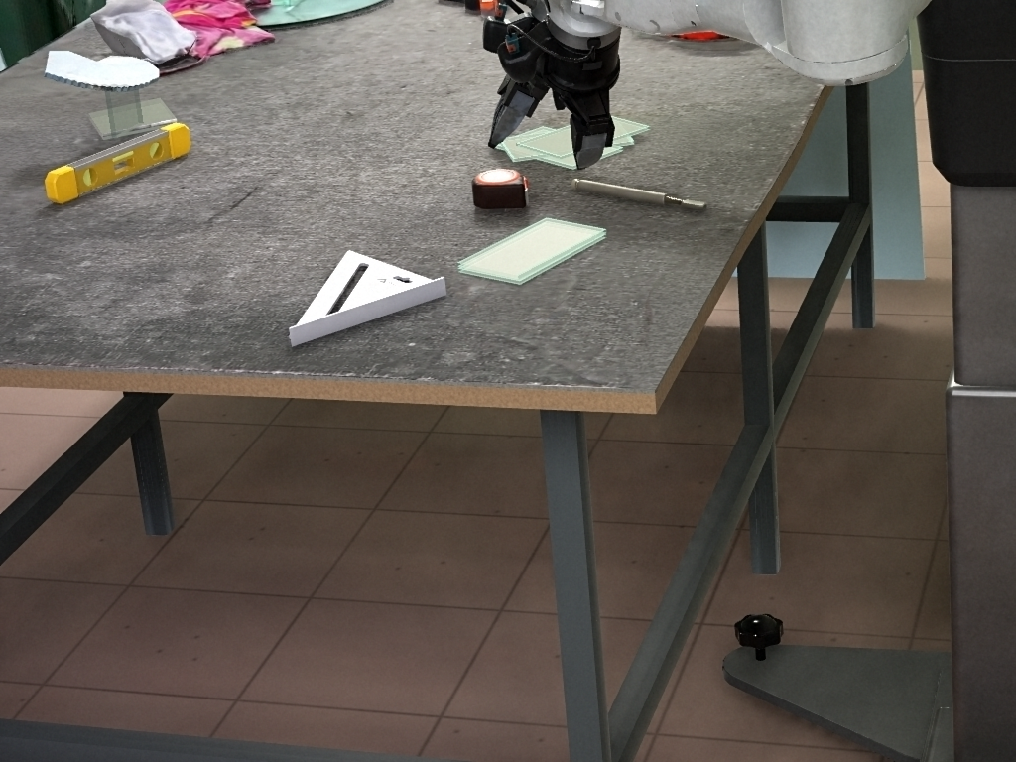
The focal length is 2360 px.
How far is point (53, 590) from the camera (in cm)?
364.6
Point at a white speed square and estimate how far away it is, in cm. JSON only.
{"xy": [366, 295], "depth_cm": 249.4}
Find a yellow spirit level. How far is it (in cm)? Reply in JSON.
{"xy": [144, 156], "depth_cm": 299.4}
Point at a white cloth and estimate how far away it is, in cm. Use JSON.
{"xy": [162, 45], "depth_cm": 347.2}
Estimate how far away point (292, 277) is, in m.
2.59
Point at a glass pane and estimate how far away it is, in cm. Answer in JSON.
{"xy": [569, 255], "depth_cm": 257.6}
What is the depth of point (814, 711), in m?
3.03
